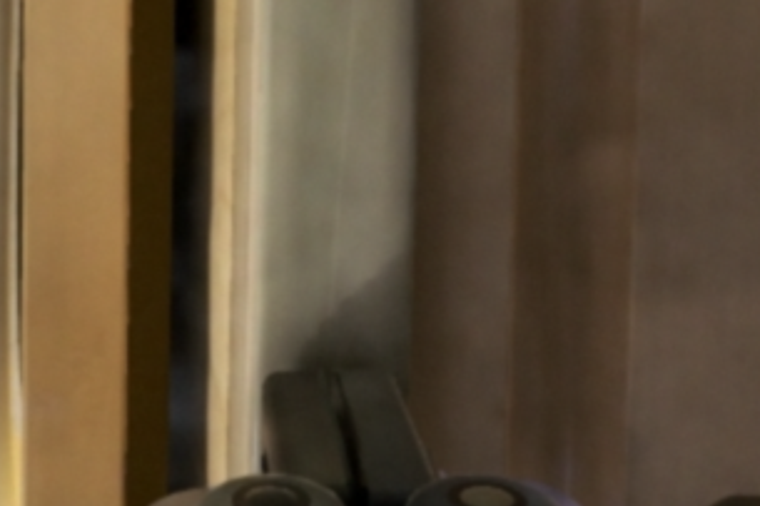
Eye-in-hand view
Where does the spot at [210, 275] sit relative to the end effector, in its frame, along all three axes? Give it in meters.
left 0.016 m, up 0.009 m and forward 0.064 m
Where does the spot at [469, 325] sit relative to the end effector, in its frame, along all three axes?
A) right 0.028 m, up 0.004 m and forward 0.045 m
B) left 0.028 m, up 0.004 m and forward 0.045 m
A)
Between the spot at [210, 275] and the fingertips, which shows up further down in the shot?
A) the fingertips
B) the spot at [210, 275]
A)
